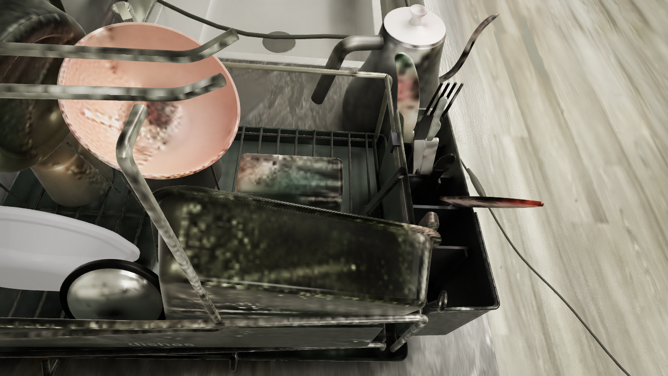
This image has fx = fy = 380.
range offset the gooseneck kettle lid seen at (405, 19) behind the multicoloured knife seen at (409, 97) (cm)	12.6
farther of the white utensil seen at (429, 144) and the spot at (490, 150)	spot at (490, 150)
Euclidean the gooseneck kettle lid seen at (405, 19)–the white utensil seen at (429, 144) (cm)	21.5
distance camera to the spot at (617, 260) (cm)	148.3
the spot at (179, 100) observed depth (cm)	13.4
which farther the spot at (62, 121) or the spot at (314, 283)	spot at (62, 121)
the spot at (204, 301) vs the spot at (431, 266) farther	spot at (431, 266)
